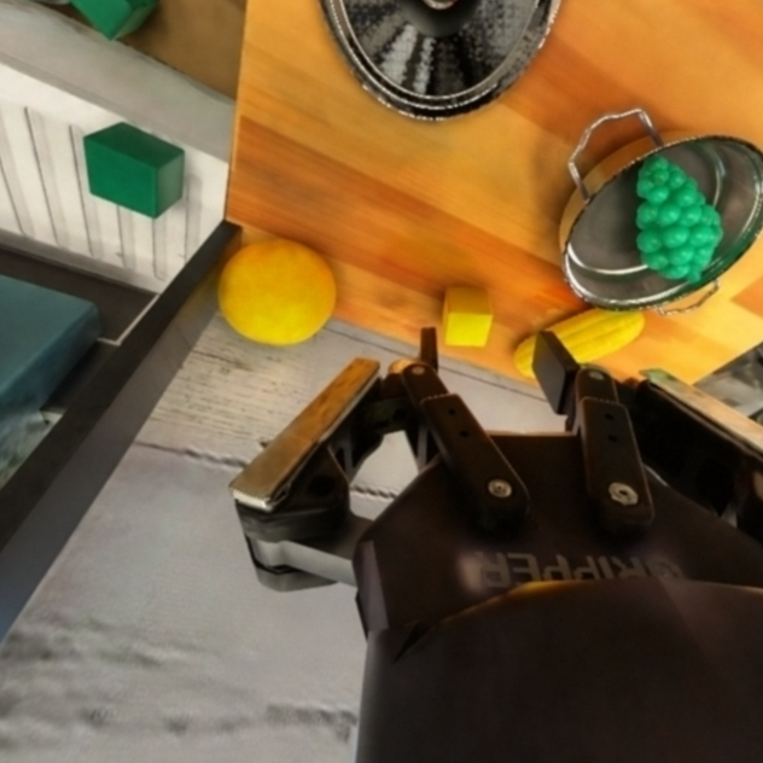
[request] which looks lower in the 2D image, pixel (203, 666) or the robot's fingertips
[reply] In the 2D image, pixel (203, 666) appears lower than the robot's fingertips.
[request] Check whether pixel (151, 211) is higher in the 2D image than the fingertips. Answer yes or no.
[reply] Yes.
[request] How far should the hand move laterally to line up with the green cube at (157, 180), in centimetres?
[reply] 15.8 centimetres to the left, more or less.
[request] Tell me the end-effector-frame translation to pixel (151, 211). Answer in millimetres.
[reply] The TCP reaches pixel (151, 211) after a tool-frame translation of 168 millimetres to the left, 57 millimetres up and 32 millimetres forward.
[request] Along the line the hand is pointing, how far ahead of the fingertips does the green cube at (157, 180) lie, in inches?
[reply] Approx. 1.1 inches.
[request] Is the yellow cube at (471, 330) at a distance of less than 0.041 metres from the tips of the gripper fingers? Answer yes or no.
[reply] No
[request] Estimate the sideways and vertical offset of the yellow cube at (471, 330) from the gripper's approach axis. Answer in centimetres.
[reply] Go 0.1 centimetres to the right and 2.1 centimetres down.
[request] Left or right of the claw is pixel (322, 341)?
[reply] From what I can see, left.
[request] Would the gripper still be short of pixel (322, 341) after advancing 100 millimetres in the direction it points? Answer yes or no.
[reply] No
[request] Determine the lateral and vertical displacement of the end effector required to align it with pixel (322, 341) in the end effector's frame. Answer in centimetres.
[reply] The in-plane displacement from the gripper axis to pixel (322, 341) amounts to 10.2 centimetres to the left and 3.4 centimetres down.
